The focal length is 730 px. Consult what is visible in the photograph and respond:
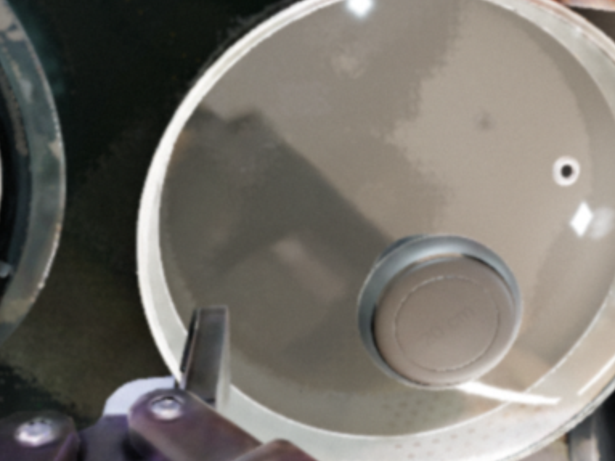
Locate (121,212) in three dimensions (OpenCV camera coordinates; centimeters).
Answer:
(-7.6, -0.7, 29.3)

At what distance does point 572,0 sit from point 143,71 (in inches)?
6.18

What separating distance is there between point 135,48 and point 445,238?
13.8cm

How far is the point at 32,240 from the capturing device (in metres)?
0.290

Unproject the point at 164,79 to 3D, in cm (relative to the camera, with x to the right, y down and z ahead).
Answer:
(-5.5, -5.8, 27.7)

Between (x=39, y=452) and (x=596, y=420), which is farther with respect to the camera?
(x=596, y=420)

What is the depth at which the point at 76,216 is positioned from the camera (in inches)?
11.51

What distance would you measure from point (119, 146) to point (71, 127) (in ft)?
0.065

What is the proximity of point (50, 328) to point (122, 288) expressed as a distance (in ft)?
0.122

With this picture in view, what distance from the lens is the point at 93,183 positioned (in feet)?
0.946

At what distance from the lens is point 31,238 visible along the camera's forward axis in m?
0.289

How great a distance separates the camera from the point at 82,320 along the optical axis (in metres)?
0.308

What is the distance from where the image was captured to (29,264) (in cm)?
29.3

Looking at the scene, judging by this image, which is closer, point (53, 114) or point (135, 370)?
point (53, 114)

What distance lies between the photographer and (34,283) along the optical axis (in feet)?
0.977

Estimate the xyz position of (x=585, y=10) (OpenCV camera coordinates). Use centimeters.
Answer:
(10.6, -8.4, 28.1)

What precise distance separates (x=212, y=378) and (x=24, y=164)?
0.648ft

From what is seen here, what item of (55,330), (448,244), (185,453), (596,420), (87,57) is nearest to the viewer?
(185,453)

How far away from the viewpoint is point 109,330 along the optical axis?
0.310 meters

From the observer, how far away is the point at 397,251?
0.223 metres

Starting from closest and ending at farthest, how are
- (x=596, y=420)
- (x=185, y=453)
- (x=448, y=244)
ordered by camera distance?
(x=185, y=453) → (x=448, y=244) → (x=596, y=420)

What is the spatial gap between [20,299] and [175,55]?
0.121 meters

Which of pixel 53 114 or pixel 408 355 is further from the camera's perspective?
pixel 53 114
